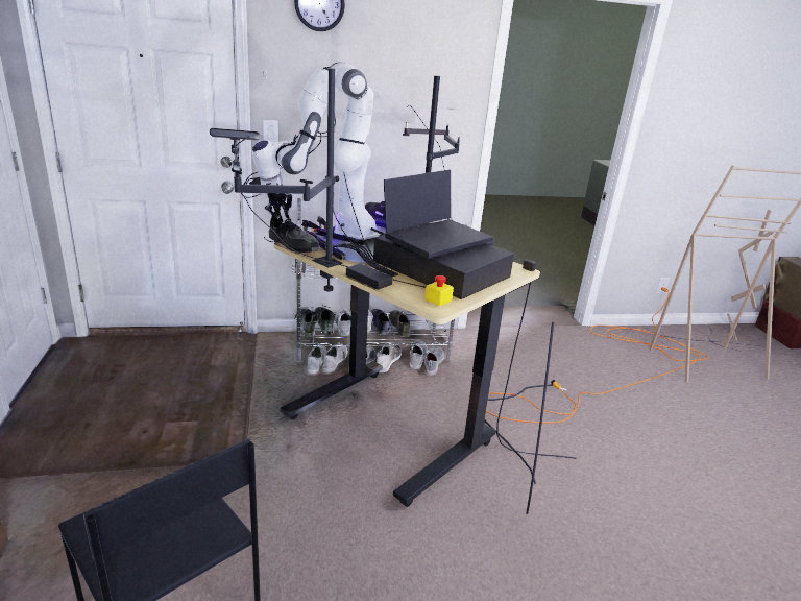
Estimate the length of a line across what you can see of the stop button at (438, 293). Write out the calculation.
True size: about 10.8 cm
Edges: (437, 305), (441, 275)
Size in the image = sqrt((441 - 437)^2 + (305 - 275)^2) = 30 px
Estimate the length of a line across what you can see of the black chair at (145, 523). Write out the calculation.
True size: about 57.7 cm
Edges: (58, 527), (257, 519)
Size in the image = sqrt((257 - 58)^2 + (527 - 519)^2) = 199 px
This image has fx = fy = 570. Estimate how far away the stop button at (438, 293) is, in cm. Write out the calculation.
Depth = focal length * true size / size in the image = 570 * 10.8 / 30 = 205.2 cm
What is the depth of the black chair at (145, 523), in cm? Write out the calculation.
Depth = focal length * true size / size in the image = 570 * 57.7 / 199 = 165.3 cm
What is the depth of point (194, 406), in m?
2.895
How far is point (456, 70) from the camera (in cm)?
314.4
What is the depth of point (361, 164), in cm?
248.6
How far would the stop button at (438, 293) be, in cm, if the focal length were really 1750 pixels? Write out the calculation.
Depth = focal length * true size / size in the image = 1750 * 10.8 / 30 = 630.0 cm
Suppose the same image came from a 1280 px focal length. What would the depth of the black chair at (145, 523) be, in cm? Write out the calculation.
Depth = focal length * true size / size in the image = 1280 * 57.7 / 199 = 371.1 cm
